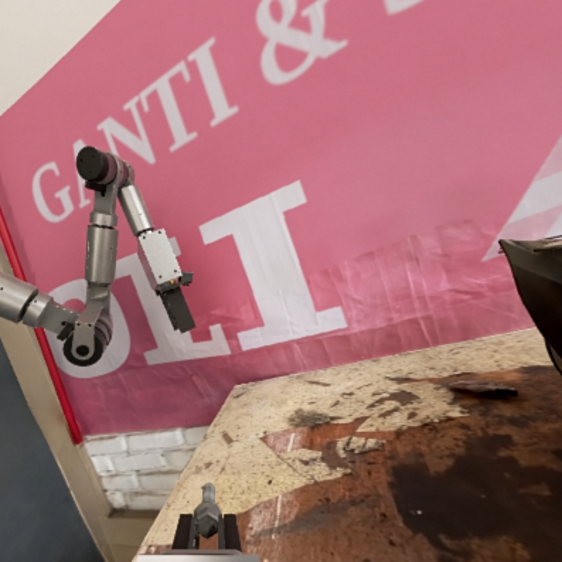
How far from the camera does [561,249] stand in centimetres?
26.3

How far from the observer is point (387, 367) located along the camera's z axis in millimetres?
579

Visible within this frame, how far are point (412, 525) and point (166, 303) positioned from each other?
468 mm

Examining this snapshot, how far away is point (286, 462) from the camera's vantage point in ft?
1.223

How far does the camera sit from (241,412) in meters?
0.529

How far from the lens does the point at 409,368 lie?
55.5 cm

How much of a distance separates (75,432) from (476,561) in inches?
38.83

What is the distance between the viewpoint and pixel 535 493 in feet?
0.946

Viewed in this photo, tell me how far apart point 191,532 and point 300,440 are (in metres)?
0.319

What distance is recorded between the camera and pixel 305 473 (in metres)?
0.348

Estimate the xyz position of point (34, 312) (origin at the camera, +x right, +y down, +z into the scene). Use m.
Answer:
(-0.397, 0.053, 0.366)

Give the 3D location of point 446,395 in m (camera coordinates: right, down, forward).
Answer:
(0.200, 0.164, 0.454)

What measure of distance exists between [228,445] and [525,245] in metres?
0.422

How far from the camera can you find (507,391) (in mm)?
424

